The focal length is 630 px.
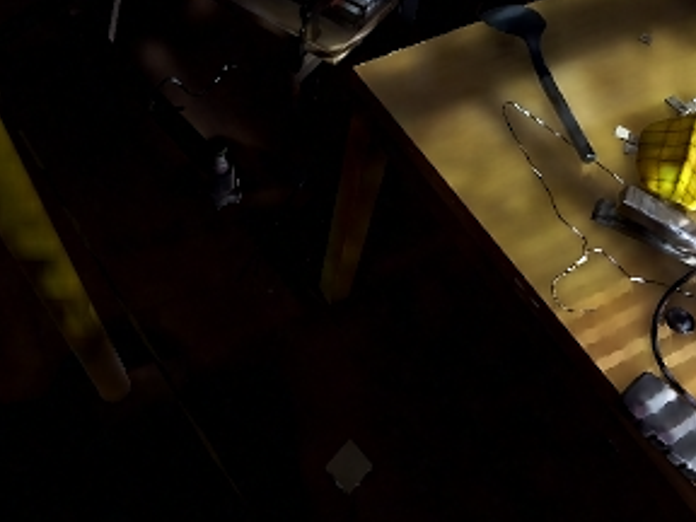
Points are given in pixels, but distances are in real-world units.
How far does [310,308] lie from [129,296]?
439 mm

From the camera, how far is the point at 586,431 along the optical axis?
4.928ft

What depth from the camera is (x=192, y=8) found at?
200.3 centimetres

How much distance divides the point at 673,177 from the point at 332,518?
2.994 feet

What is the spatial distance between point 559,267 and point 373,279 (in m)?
0.827

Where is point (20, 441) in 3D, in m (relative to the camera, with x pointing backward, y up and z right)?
(-1.308, -0.368, -0.688)

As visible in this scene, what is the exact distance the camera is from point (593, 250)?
82.5 centimetres

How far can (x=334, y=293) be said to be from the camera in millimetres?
1504

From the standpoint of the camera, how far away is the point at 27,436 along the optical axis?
131.4 cm

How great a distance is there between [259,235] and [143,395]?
1.614 feet

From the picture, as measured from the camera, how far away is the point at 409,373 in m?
1.506

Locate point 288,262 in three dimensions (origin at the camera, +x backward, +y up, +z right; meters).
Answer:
(-1.597, 0.006, -0.158)

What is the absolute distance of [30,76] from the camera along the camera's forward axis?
5.824ft

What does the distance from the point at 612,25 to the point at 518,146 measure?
346 millimetres

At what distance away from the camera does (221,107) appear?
5.941ft

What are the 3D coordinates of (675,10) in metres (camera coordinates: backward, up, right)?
(-1.088, 0.437, 0.559)

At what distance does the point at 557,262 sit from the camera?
2.653ft
